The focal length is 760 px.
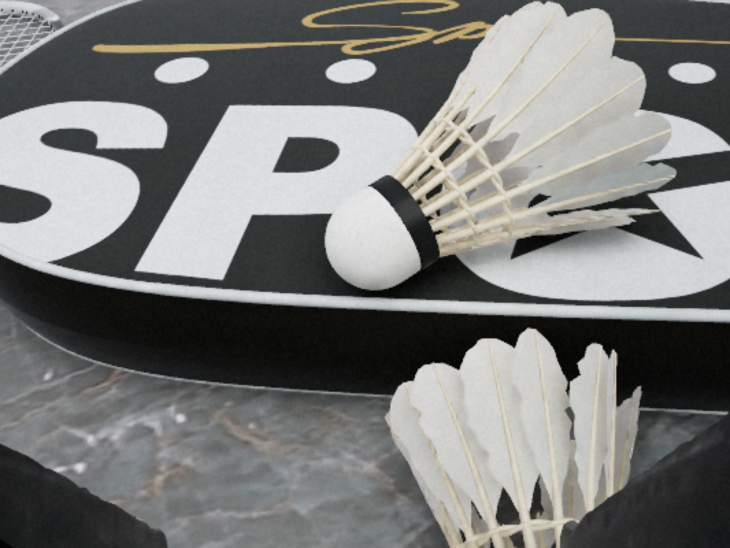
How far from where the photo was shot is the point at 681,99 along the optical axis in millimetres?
264

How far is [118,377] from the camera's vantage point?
253 mm

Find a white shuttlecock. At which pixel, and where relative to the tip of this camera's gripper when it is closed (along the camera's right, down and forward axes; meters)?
[451, 410], offset (0.020, -0.002, 0.066)

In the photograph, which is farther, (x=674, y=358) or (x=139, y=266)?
(x=139, y=266)

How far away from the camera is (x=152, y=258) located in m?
0.23

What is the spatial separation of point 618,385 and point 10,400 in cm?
19.1

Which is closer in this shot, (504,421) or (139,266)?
(504,421)

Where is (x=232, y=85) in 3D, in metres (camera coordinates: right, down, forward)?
(-0.053, -0.075, 0.303)

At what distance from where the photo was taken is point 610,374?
0.17m

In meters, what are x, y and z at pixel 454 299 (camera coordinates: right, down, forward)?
(0.024, 0.007, 0.200)

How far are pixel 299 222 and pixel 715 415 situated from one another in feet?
0.44

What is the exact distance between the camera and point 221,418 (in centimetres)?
23.6

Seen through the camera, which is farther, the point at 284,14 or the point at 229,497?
the point at 284,14

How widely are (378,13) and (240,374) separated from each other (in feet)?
0.63

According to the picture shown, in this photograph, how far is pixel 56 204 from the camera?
0.820ft

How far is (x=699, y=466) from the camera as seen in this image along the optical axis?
0.06 metres

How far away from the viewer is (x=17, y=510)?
0.07 metres

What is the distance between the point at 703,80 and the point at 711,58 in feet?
0.06
